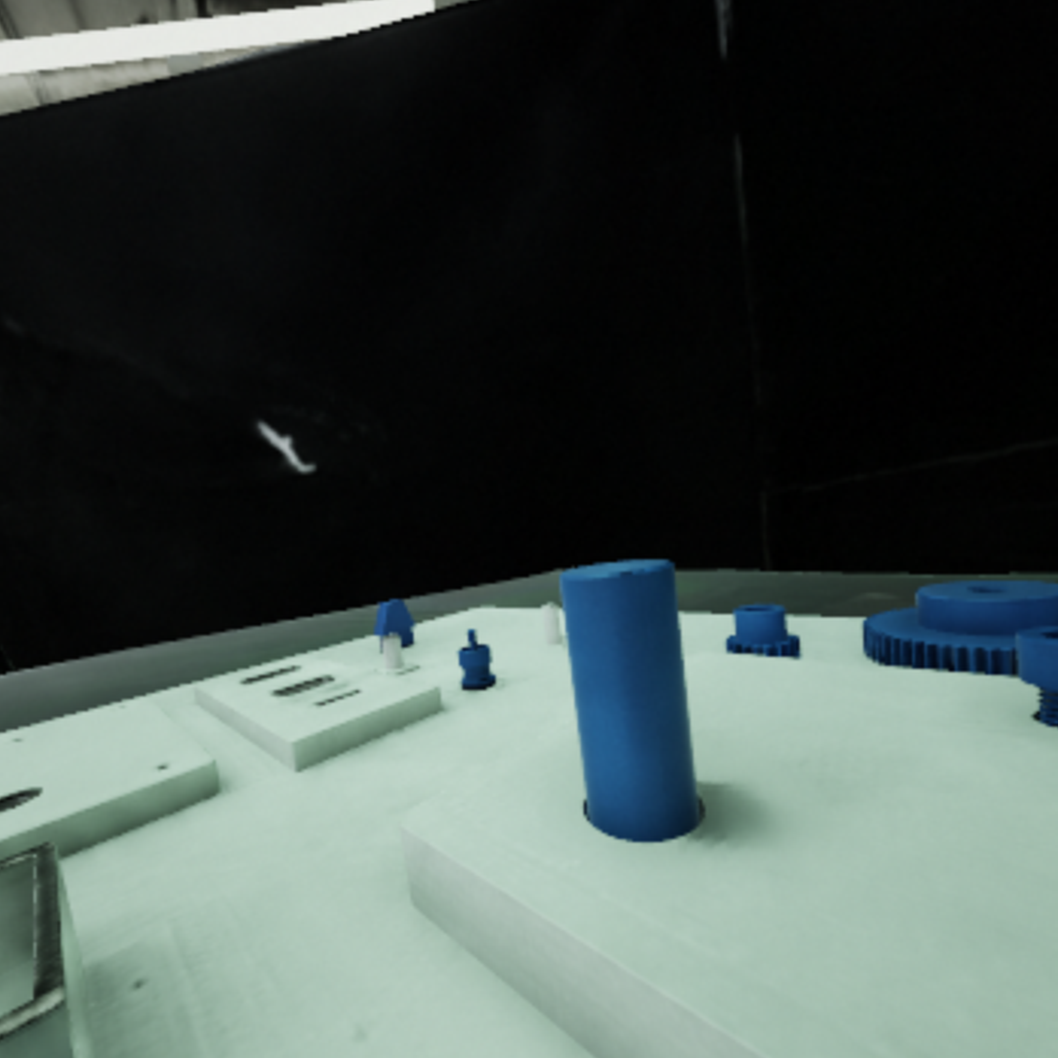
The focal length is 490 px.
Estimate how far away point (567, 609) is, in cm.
6.9
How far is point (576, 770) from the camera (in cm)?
8.6
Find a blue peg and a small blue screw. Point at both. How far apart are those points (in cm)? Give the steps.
Blue peg: pixel (633, 615), depth ≈ 6.3 cm
Small blue screw: pixel (1053, 661), depth ≈ 7.8 cm
Gap across the image ≈ 7.0 cm
Depth gap = 7.8 - 6.3 = 1.5 cm
Total distance = √(gap across the image² + depth gap²) = √(7.0² + 1.5²) = 7.2 cm
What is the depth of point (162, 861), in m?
0.099
